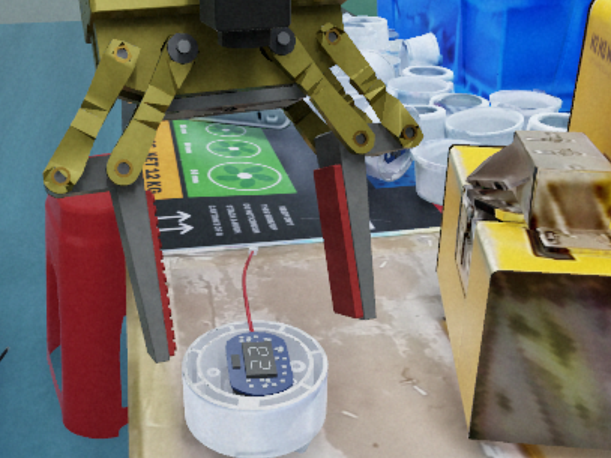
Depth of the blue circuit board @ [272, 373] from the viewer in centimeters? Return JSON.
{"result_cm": 25.8}
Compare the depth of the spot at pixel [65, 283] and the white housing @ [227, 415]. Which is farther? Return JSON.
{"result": "spot at pixel [65, 283]"}
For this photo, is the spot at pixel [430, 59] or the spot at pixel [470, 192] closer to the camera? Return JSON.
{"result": "spot at pixel [470, 192]"}
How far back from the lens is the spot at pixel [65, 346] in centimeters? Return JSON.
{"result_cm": 124.8}
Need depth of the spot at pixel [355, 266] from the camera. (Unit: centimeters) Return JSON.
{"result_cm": 26.2}
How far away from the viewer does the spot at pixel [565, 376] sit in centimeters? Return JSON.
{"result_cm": 25.2}
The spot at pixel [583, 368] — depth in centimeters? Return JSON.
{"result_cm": 25.0}
